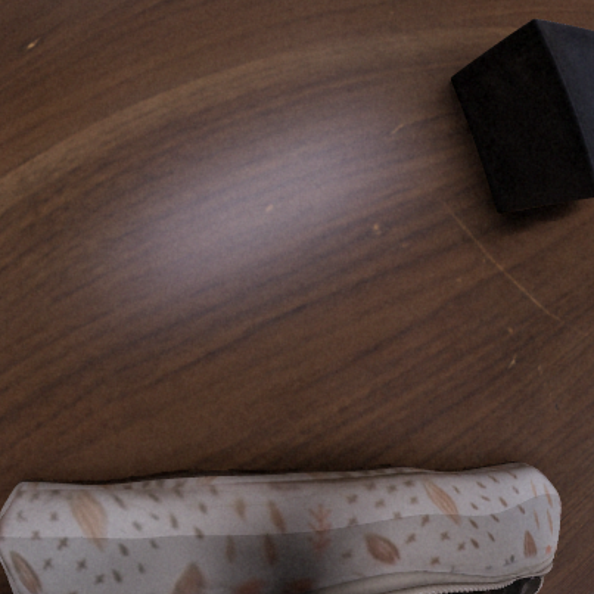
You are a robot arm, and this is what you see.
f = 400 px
1. Need the closer of the gray block at [544, 146] and the spot at pixel [445, 118] to the camera.
The gray block at [544, 146].
2. The spot at pixel [311, 531] is less than 50 millimetres from camera, true? Answer yes or no.
No.
3. What's the depth to the spot at pixel [506, 562]? Don't use digits.
Ninety millimetres.
